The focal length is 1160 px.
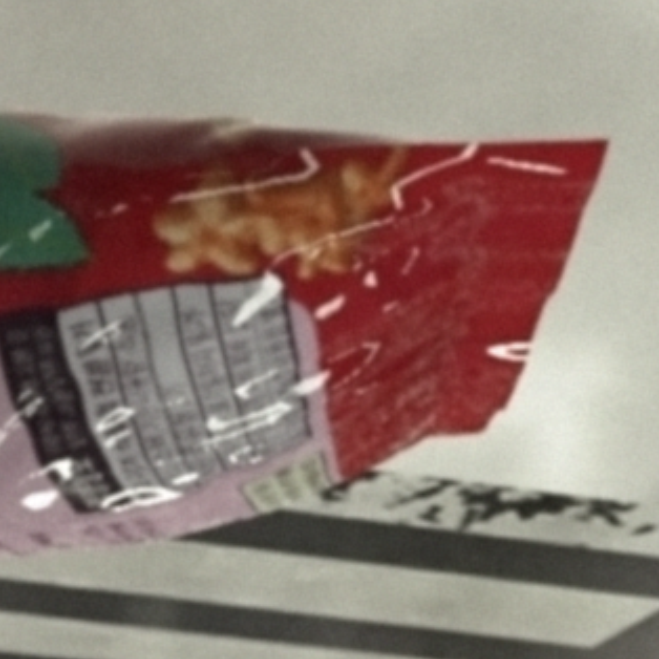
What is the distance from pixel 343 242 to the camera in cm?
14.0

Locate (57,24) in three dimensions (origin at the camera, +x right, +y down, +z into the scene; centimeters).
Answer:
(-8.5, -9.6, 35.4)

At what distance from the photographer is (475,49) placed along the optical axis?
1.182 feet

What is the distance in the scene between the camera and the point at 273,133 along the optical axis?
13.6 centimetres

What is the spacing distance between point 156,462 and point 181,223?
0.051m

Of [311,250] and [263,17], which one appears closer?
[311,250]

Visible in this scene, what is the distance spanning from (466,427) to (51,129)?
152 millimetres

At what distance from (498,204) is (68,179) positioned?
0.176 ft

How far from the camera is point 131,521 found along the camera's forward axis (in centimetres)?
20.4

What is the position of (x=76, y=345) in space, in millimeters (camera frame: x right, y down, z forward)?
(-33, 2, 151)

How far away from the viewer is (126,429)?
16.9cm

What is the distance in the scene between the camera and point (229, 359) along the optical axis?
0.515 ft

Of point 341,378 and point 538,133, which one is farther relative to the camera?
point 538,133

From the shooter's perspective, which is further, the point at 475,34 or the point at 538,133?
the point at 538,133

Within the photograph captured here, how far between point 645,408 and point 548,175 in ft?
1.549

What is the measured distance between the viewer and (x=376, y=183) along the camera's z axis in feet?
0.435

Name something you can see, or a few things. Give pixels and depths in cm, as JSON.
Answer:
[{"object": "red snack bag", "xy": [194, 299], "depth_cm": 14.6}]

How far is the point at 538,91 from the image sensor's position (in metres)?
0.377
